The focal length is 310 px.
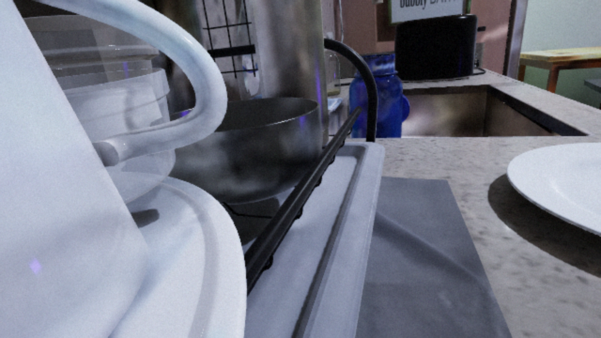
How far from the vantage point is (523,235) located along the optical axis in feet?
0.741

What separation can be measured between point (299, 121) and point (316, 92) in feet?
0.306

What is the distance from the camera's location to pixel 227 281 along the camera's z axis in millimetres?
70

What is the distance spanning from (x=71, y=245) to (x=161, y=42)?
0.200 ft

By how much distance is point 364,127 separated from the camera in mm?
542

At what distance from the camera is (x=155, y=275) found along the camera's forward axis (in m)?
0.081

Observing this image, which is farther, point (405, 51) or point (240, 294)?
point (405, 51)

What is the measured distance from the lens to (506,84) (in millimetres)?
841

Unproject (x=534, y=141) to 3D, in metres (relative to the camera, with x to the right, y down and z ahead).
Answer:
(0.308, -0.036, 0.406)

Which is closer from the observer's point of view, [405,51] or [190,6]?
[190,6]

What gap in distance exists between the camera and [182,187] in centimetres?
13.3

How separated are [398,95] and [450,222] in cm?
32.9

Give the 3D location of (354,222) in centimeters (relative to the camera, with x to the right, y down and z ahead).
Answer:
(2.9, 2.9, 16.7)

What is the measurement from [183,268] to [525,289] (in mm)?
194

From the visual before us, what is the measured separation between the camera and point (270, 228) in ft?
0.356

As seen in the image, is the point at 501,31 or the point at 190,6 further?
the point at 501,31

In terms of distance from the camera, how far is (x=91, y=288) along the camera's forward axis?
0.207 feet
